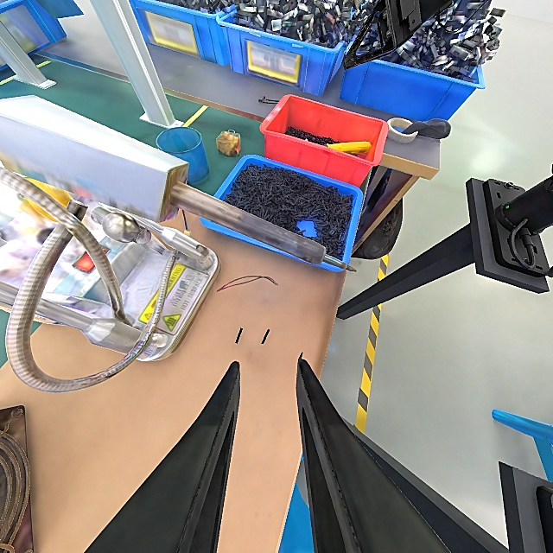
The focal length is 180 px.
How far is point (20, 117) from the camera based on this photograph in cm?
7.2

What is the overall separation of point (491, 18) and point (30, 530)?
94.5cm

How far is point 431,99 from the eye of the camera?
0.397 m

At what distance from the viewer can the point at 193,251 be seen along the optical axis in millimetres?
204

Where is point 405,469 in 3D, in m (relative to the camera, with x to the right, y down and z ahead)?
(0.253, 0.378, 0.354)

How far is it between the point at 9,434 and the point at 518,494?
1.571 feet

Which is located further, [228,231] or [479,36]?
[479,36]

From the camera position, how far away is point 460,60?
38.0 centimetres

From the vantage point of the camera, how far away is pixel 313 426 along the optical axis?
0.061 m

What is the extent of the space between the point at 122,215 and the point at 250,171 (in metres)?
0.256

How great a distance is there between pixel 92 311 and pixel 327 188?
14.08 inches

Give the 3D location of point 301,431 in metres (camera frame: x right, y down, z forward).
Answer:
(0.011, 0.067, 0.078)

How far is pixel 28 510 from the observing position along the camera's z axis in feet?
0.500

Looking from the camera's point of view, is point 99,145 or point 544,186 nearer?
point 99,145

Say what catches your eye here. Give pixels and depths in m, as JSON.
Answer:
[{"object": "red tray", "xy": [293, 111], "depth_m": 0.357}]

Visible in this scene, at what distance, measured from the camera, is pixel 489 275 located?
282 mm

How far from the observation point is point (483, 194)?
0.347m

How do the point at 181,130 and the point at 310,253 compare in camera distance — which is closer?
the point at 310,253
